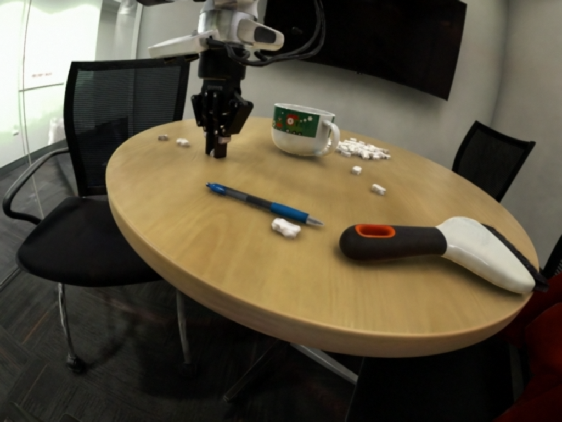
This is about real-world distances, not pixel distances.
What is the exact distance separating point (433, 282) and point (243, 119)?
317 mm

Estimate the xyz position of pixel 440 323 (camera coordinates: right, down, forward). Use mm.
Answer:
(121, 85, 154)

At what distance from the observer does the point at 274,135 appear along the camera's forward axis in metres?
0.466

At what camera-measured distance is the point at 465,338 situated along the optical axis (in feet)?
0.494

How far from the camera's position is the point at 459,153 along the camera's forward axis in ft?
3.416

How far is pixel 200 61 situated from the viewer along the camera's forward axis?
31.4 centimetres

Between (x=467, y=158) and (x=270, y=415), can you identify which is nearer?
(x=270, y=415)

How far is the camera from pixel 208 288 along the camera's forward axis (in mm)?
167

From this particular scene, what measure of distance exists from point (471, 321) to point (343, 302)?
117mm

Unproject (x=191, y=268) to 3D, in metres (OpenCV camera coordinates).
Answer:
(-0.065, 0.042, 0.175)

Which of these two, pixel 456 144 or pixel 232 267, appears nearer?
pixel 232 267

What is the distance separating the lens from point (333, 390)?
72.3 centimetres

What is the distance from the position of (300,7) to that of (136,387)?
6.375 ft

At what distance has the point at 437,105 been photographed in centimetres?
144.2

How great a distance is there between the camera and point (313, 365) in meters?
0.813

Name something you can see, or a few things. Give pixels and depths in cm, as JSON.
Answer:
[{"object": "blue pen", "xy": [271, 206], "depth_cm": 26.1}, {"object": "white dustpan brush", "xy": [461, 238], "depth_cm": 21.0}, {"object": "white mug", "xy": [315, 123], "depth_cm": 42.7}]

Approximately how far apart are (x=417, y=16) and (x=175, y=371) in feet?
6.912

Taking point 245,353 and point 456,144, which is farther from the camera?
point 456,144
